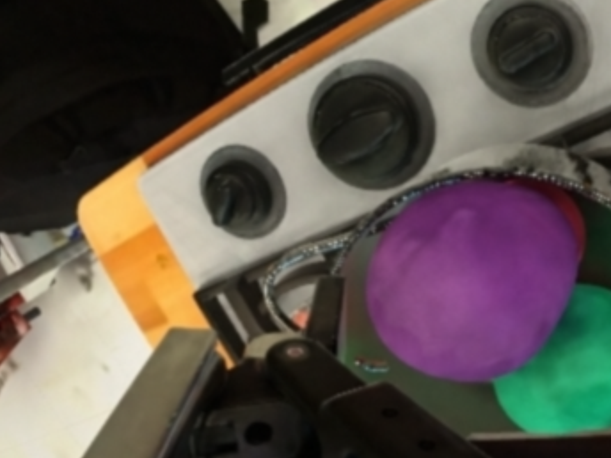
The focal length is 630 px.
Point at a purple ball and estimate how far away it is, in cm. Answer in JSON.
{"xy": [491, 276], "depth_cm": 16.1}
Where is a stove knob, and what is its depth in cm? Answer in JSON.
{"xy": [372, 123], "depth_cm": 25.5}
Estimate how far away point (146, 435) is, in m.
0.081
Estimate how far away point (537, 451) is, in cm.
8.8
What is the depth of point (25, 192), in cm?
77.2
